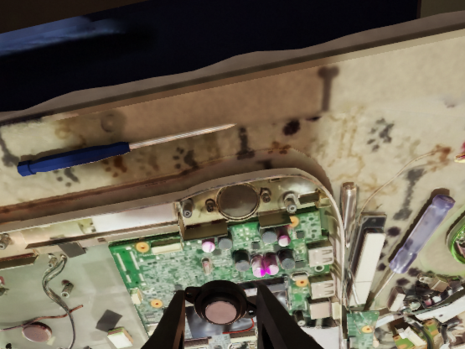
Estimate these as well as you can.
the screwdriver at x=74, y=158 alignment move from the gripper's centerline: 7.2 cm left, 4.1 cm up.
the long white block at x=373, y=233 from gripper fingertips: 10.4 cm.
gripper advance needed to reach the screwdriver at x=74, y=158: 5.2 cm.
